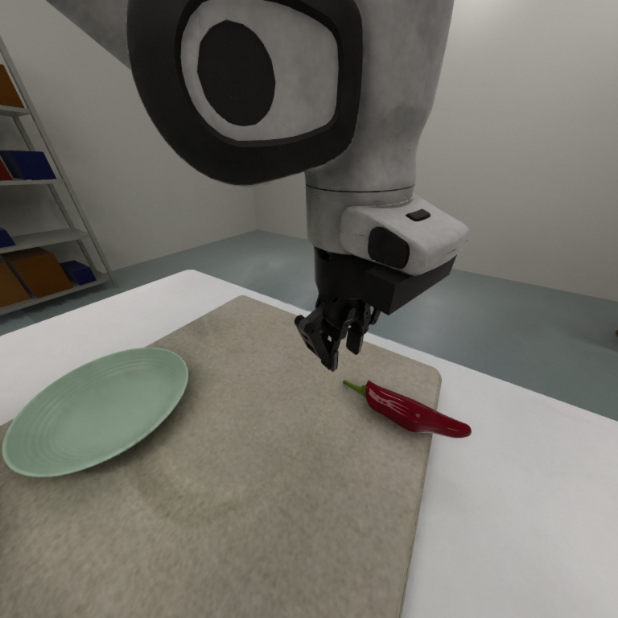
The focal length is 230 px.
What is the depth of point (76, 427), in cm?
30.2
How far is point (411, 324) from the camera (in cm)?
189.4
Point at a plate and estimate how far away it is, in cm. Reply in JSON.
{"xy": [43, 440], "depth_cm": 28.1}
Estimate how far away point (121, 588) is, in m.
0.194
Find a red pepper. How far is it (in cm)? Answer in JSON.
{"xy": [404, 410], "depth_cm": 30.4}
